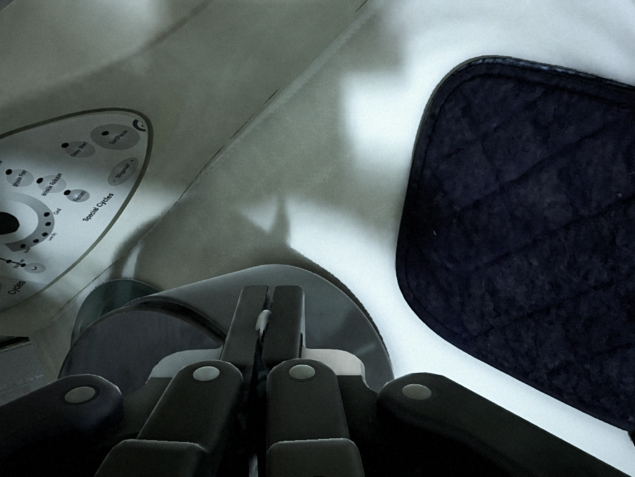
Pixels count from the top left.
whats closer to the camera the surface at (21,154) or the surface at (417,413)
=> The surface at (417,413)
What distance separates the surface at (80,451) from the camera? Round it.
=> 9 cm
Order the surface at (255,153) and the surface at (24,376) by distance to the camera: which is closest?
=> The surface at (255,153)
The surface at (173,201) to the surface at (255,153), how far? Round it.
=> 10 cm
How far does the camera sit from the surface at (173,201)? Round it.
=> 50 cm
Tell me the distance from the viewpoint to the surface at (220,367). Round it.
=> 10 cm
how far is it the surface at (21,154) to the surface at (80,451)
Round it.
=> 39 cm
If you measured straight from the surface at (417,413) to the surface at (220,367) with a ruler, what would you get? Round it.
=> 3 cm
